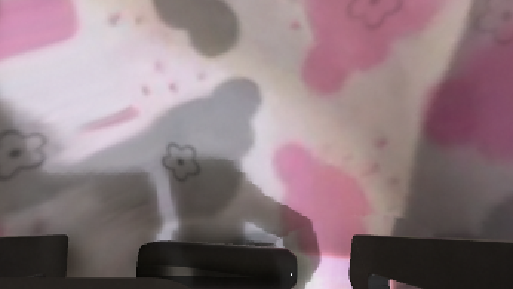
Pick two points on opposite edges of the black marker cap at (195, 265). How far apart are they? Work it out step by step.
Actual span ~ 5.0 cm
Edge pixels: (136, 262), (297, 272)
Apparent span = sqrt((297 - 136)**2 + (272 - 262)**2) = 161 px
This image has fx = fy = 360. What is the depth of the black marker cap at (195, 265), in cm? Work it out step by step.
Depth = focal length * actual span / apparent span = 360 * 5.0 / 161 = 11.2 cm
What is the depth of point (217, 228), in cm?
12.5
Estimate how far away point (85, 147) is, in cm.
11.7
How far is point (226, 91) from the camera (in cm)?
13.0
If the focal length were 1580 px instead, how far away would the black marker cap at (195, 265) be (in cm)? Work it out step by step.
Depth = focal length * actual span / apparent span = 1580 * 5.0 / 161 = 49.1 cm
